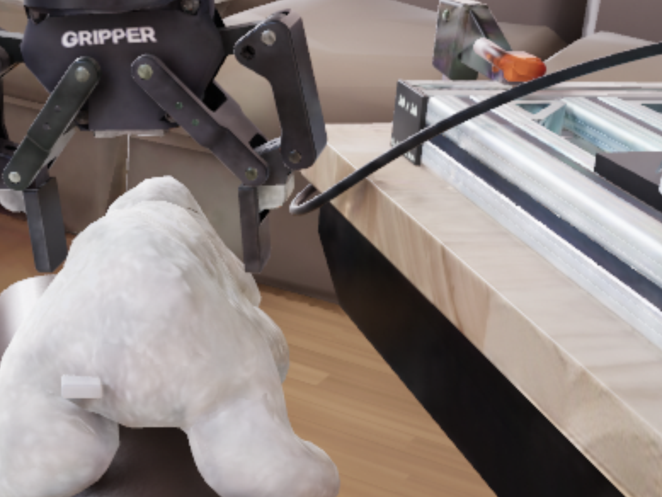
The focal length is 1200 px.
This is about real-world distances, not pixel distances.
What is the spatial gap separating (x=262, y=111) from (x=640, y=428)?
6.278 ft

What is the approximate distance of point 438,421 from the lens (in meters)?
0.557

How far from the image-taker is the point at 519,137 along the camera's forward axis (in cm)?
55.9

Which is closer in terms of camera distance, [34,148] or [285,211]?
[34,148]

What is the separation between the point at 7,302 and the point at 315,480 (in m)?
0.248

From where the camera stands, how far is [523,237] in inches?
20.92

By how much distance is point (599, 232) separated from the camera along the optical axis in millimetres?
472

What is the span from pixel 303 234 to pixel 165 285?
72.10 inches

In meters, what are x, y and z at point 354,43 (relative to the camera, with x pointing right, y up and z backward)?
(0.047, 0.404, -2.374)

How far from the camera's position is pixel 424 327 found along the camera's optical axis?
22.26 inches

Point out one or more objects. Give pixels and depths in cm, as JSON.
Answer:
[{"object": "white teddy bear", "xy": [135, 279], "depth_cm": 45.6}]

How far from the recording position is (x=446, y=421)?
0.548m

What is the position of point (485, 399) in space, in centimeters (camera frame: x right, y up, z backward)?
(6.5, -6.4, -50.9)

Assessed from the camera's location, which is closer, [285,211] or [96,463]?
[96,463]

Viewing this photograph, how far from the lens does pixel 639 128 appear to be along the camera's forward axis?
596 millimetres

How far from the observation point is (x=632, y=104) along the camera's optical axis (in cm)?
65.1

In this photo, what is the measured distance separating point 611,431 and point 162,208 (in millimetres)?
219

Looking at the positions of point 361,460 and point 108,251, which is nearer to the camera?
point 108,251
